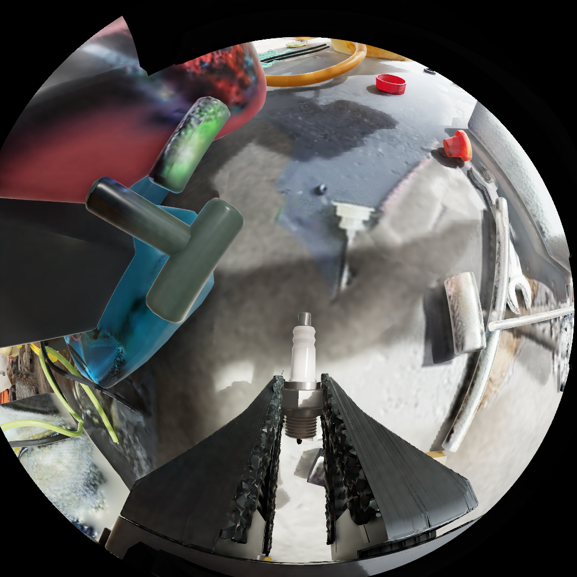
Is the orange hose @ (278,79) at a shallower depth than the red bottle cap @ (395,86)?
No
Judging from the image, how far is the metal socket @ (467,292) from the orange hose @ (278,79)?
32.5 cm
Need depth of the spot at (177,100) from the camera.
5.2 cm
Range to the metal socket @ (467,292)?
9.9 cm
